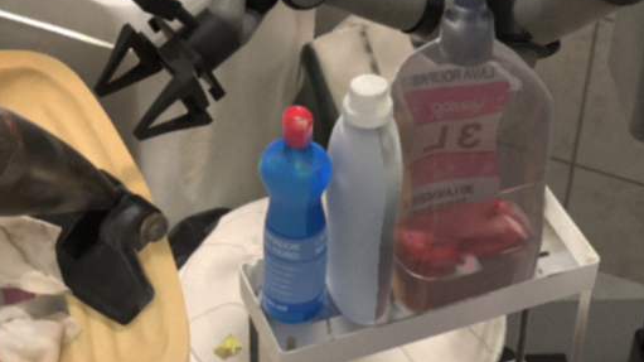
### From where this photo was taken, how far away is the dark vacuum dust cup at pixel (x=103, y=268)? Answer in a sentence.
From where the picture was taken, the dark vacuum dust cup at pixel (x=103, y=268) is about 1.58 metres away.

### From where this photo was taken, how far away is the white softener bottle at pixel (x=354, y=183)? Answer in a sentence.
From where the picture was taken, the white softener bottle at pixel (x=354, y=183) is about 1.37 metres away.

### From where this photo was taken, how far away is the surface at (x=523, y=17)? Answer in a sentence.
From where the picture was taken, the surface at (x=523, y=17) is about 1.67 metres away.

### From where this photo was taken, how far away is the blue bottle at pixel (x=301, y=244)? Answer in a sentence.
From where the picture was taken, the blue bottle at pixel (x=301, y=244) is about 1.41 metres away.

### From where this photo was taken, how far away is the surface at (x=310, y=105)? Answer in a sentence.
From where the picture was taken, the surface at (x=310, y=105) is about 2.30 metres away.

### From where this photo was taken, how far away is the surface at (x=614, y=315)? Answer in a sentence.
From where the picture was taken, the surface at (x=614, y=315) is about 2.40 metres away.

